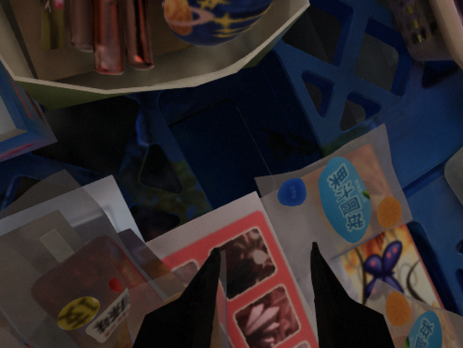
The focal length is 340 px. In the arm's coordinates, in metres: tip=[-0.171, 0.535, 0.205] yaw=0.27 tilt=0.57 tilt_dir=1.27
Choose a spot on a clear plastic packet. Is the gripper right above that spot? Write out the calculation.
Clear plastic packet: at (14, 255)
Going straight down, the gripper lands at: (210, 217)
Gap right in the image ≈ -0.088 m
Gap up in the image ≈ -0.008 m
Image right, in the arm's axes = (cos(yaw), sin(yaw)) = (cos(0.27), sin(0.27)) = (0.964, 0.267)
Image up, in the arm's axes = (-sin(yaw), cos(yaw)) = (-0.267, 0.964)
Move = gap right × image right + gap up × image up = -0.088 × (0.964, 0.267) + (-0.008) × (-0.267, 0.964) = (-0.083, -0.031) m
Target = tip + move = (-0.171, 0.535) + (-0.083, -0.031) = (-0.254, 0.504) m
Length of the move = √((-0.083)² + (-0.031)²) = 0.089 m
Lined up (within 0.02 m)? 0.089 ≥ 0.02, so no
